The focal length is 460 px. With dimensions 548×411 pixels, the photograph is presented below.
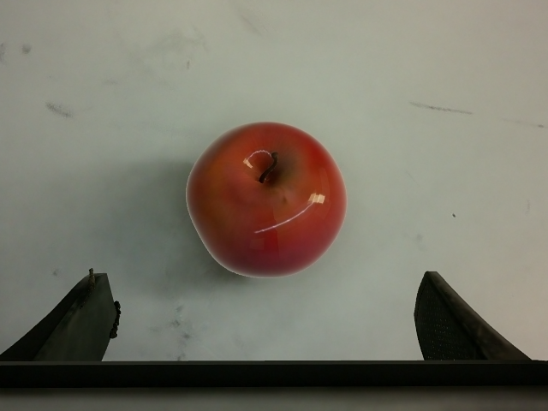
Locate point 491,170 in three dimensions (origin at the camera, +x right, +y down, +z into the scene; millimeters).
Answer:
(136, -22, 287)

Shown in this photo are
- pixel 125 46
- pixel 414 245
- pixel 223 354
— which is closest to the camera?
pixel 223 354

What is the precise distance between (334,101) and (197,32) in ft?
0.368

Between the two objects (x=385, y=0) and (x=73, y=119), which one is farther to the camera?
(x=385, y=0)

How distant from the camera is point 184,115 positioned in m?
0.303

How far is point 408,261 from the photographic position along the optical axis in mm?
264

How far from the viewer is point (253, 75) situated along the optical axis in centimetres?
31.5

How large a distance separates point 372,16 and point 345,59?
0.045 m

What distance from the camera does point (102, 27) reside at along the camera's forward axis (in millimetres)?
332

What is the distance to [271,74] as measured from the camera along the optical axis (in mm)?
316

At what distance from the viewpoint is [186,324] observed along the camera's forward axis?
0.250m

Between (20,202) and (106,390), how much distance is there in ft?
0.936

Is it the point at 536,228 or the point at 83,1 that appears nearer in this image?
the point at 536,228

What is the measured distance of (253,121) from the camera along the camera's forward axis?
0.301m

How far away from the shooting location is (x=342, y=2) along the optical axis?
1.121 feet

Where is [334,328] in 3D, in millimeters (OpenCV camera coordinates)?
(33, 67, 250)

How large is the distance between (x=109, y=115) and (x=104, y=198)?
0.196 feet

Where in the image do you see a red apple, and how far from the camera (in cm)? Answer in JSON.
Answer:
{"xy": [261, 180], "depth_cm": 21.0}
